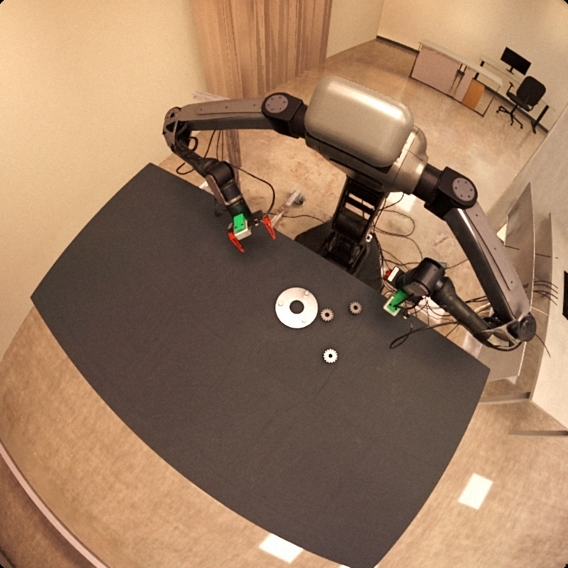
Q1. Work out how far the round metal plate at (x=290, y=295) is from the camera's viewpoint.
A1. 0.92 m

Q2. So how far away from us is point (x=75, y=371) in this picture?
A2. 1.60 m

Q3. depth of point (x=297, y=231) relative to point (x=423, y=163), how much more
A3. 1.56 m

